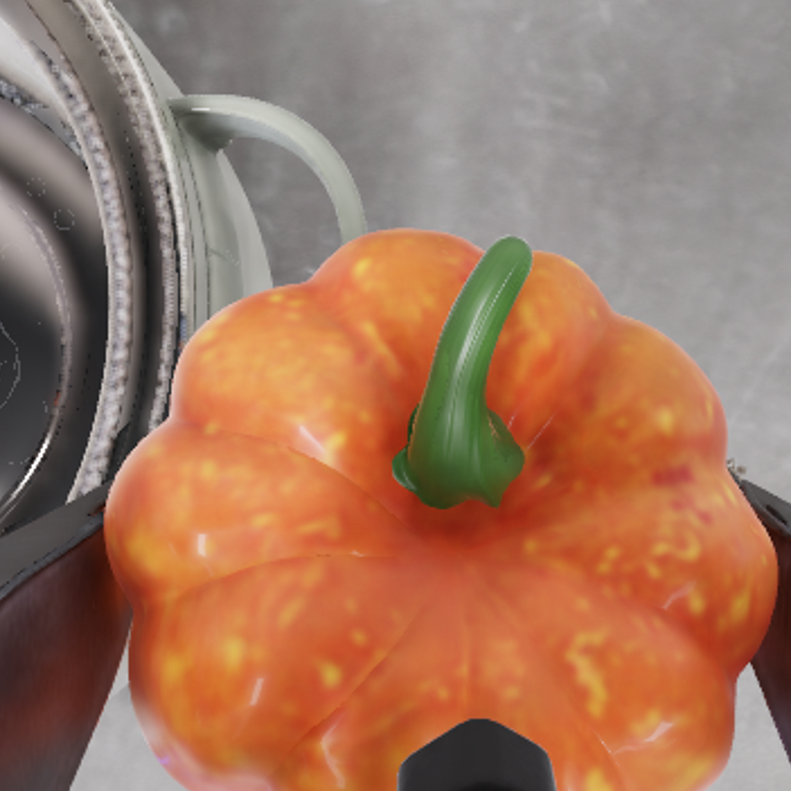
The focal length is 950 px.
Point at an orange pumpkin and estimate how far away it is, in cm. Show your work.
Location: (411, 388)
Opposite edges: (166, 419), (734, 723)
Size in the image = √((734 − 166)² + (723 − 419)²) = 644 px
Physical size ≈ 6.7 cm
Distance = focal length × physical size ÷ size in the image = 950 × 6.7 ÷ 644 = 9.9 cm
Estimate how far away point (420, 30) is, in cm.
33.8
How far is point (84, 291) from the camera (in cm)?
27.6
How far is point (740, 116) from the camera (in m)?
0.337
